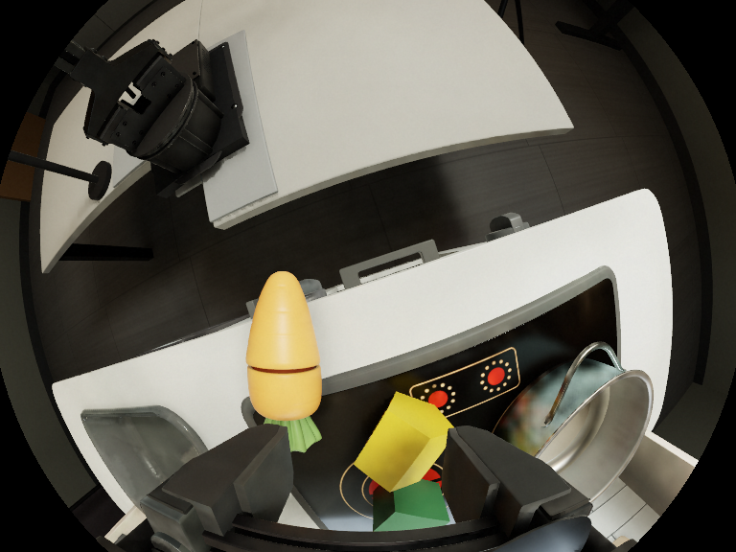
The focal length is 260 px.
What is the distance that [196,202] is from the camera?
0.691 metres

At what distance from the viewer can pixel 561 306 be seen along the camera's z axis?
0.430ft

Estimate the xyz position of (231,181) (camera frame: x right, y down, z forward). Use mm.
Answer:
(-153, -106, 252)

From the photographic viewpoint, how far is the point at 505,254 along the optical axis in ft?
0.439

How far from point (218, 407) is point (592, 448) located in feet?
0.931

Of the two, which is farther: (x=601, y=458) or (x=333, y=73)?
(x=333, y=73)

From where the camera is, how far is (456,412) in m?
0.134

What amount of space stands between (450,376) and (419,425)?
3.8 cm

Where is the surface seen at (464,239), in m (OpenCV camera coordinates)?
(0.266, -0.102, 0.683)

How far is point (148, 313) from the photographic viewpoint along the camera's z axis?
70.9 centimetres

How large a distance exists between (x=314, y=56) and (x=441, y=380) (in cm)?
38.0

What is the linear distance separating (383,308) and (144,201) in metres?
1.052

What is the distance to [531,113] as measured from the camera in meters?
0.249

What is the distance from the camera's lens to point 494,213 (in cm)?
67.9

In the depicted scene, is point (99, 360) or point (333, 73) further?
point (99, 360)

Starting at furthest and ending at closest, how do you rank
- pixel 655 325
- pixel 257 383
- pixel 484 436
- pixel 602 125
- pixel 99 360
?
pixel 99 360, pixel 602 125, pixel 655 325, pixel 257 383, pixel 484 436

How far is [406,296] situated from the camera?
13.6 cm
